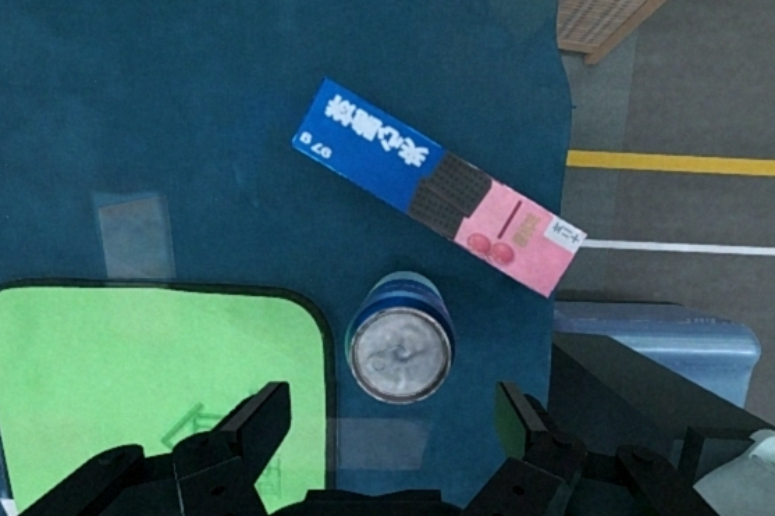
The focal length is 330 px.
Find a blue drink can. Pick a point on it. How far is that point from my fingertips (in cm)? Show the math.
Where the fingertips would meet: pixel (393, 397), depth ~ 14.3 cm
Blue drink can: pixel (400, 359), depth ~ 17.4 cm
Forward = object depth - fingertip depth = 17.4 - 14.3 = 3.1 cm
Right of the fingertips ~ 0.1 cm
Down from the fingertips ~ -0.9 cm
Straight-line distance = sqrt(forward**2 + right**2 + down**2) = sqrt(3.1**2 + 0.1**2 + (-0.9)**2) = 3.2 cm
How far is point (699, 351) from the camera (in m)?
0.651
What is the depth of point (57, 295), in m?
0.272
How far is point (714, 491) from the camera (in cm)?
28.7
